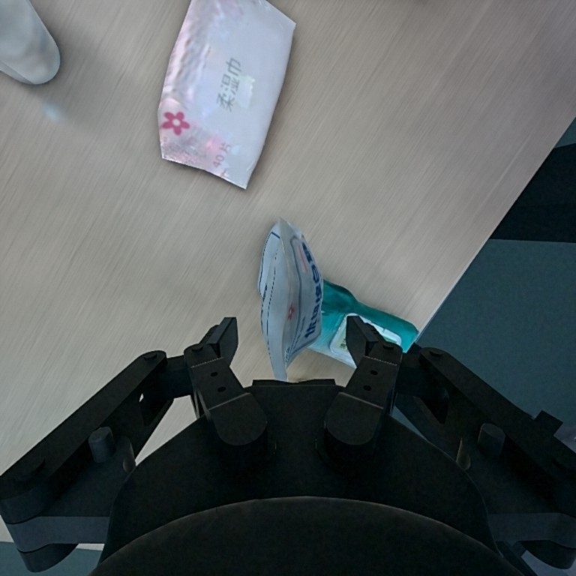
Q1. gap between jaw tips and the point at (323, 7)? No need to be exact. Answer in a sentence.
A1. From the fingertips, the distance to the point at (323, 7) comes to 36 centimetres.

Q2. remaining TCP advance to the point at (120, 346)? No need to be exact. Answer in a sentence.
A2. The fingertips would draw level with the point at (120, 346) after a forward move of 12 centimetres.

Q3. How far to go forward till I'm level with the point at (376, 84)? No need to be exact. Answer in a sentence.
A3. The forward offset of the point at (376, 84) from the gripper's fingertips along the gripper's axis is 21 centimetres.

